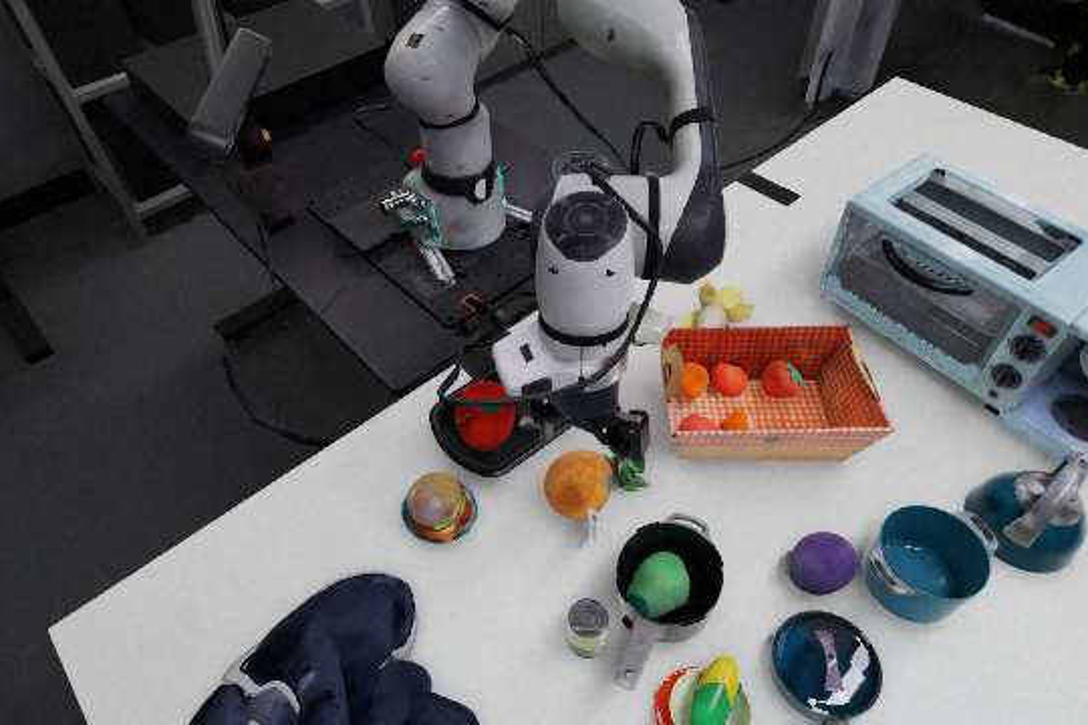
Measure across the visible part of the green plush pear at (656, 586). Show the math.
Real size ≈ 5.8 cm
Opposite edges: (644, 561), (669, 610)
Size in pixels = √((669 - 644)² + (610 - 561)²) = 55 px
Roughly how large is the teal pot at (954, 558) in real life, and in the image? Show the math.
Real size ≈ 13.1 cm
Opposite edges: (912, 622), (940, 509)
Size in pixels = √((940 - 912)² + (622 - 509)²) = 116 px
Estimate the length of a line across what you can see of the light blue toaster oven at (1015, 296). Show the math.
Real size ≈ 25.5 cm
Opposite edges: (971, 392), (1054, 215)
Size in pixels = √((1054 - 971)² + (392 - 215)²) = 195 px
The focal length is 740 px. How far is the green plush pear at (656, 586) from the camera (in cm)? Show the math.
Distance from the camera = focal length · real size / size in pixels = 740 · 5.8 / 55 = 78.0 cm
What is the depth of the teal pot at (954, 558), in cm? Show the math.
Distance from the camera = focal length · real size / size in pixels = 740 · 13.1 / 116 = 83.6 cm
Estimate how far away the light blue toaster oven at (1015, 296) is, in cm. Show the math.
Distance from the camera = focal length · real size / size in pixels = 740 · 25.5 / 195 = 96.8 cm
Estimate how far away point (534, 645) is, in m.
0.836
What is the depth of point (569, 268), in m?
0.599
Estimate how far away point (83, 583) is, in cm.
171.6
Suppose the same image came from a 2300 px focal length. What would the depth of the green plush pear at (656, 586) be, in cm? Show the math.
Distance from the camera = focal length · real size / size in pixels = 2300 · 5.8 / 55 = 242.5 cm
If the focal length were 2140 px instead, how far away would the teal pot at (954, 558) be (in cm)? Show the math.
Distance from the camera = focal length · real size / size in pixels = 2140 · 13.1 / 116 = 241.7 cm
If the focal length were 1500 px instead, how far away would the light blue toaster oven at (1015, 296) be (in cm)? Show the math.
Distance from the camera = focal length · real size / size in pixels = 1500 · 25.5 / 195 = 196.2 cm
